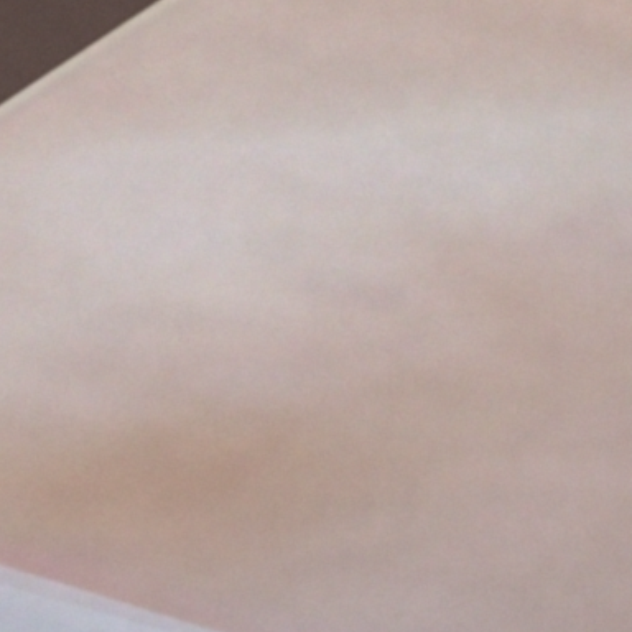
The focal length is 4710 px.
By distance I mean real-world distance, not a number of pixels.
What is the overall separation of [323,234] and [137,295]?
0.030 m

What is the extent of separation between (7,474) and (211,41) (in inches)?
4.99

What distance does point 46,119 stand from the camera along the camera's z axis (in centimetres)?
68.4

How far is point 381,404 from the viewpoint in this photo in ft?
2.003

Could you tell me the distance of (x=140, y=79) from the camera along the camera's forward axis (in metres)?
0.694

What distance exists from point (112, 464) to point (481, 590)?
0.055 meters

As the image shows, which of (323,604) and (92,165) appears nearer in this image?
(323,604)

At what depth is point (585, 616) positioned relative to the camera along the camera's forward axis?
1.855 feet

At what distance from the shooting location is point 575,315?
63.0cm

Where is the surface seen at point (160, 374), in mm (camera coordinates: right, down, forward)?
(-20, 8, 618)

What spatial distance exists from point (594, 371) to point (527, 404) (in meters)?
0.012

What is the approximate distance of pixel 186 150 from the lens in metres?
0.674

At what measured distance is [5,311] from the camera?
63.4 cm

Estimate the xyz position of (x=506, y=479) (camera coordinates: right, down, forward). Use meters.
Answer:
(0.024, 0.021, 0.593)

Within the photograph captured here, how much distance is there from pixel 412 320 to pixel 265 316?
2.0 centimetres

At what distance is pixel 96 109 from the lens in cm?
68.6

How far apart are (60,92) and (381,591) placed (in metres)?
0.145

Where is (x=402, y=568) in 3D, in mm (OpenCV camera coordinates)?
(11, 31, 575)

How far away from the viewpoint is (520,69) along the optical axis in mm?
695
